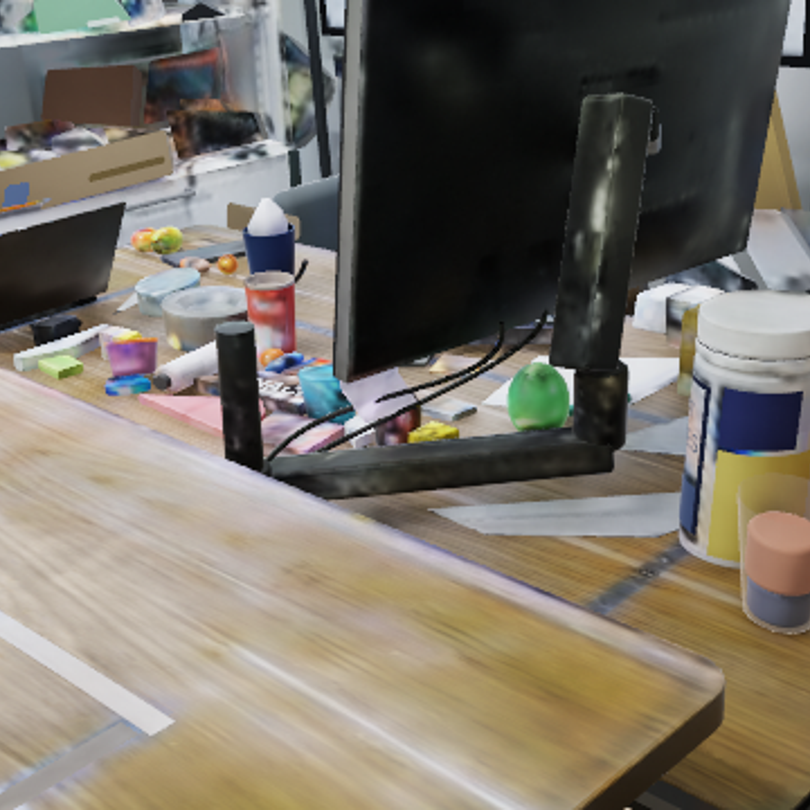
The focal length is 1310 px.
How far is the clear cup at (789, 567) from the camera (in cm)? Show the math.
Actual size ≈ 12.2 cm
Endpoints: (789, 475), (789, 633)
Size in the image = 633 − 475 = 158 px
Distance = focal length × actual size / size in the image = 1310 × 12.2 / 158 = 101.2 cm
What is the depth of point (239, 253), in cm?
203.2
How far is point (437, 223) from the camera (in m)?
1.127
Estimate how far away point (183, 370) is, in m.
1.514
